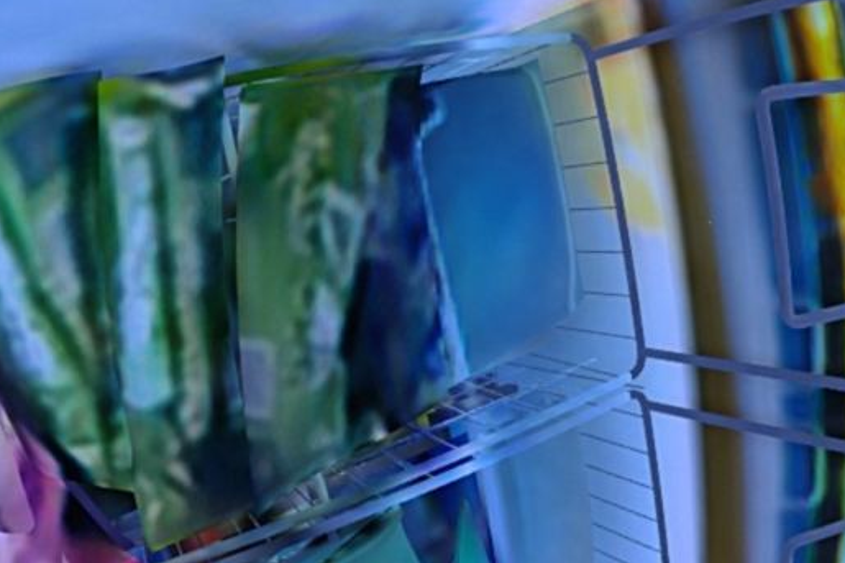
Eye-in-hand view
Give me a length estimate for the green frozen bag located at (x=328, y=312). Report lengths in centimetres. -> close to 16 centimetres
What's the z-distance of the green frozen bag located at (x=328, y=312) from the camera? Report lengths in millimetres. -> Its depth is about 254 millimetres.
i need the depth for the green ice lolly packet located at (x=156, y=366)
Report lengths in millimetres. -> Approximately 225 millimetres.
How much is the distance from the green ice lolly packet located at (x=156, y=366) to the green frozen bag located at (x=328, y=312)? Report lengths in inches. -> Just about 3 inches.
